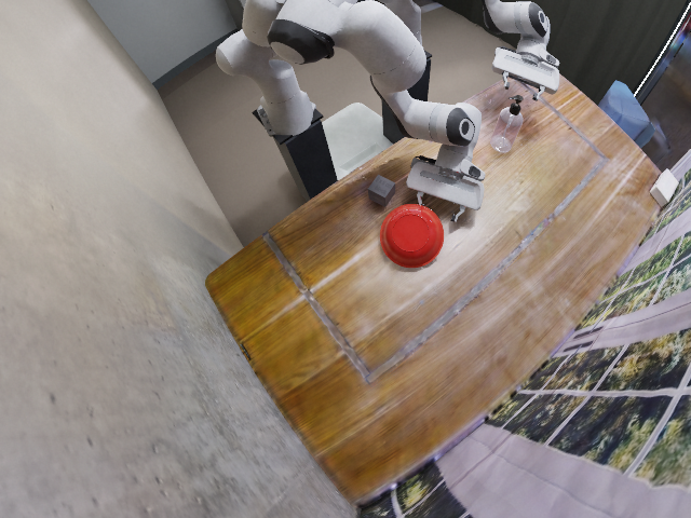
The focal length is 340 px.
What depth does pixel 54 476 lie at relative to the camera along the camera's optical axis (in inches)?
6.58

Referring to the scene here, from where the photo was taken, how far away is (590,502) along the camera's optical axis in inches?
8.64

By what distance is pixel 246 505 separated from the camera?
15.01 inches

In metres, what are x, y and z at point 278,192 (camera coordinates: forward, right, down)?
(1.961, -0.404, -0.398)

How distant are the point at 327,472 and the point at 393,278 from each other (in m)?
0.510

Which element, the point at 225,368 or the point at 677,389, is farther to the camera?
the point at 225,368

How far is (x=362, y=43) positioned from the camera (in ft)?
1.502

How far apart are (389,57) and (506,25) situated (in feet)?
1.782

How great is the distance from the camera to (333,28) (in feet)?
1.485

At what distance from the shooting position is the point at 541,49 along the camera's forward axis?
70.2 centimetres

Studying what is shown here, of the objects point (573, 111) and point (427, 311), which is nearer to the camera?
point (427, 311)

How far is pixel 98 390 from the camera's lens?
0.297 metres

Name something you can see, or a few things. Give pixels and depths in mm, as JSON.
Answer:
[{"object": "clear dispenser bottle", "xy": [503, 133], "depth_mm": 831}, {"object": "red round dish", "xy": [417, 228], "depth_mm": 783}, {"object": "dark grey block", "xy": [378, 188], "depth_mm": 858}]

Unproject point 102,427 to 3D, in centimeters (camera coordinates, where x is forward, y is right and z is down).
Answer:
(26.4, -26.3, 18.2)

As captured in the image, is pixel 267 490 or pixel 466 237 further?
pixel 466 237

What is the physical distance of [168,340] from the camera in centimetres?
52.9

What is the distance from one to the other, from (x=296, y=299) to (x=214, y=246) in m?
0.596

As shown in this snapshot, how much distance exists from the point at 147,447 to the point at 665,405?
0.611 meters
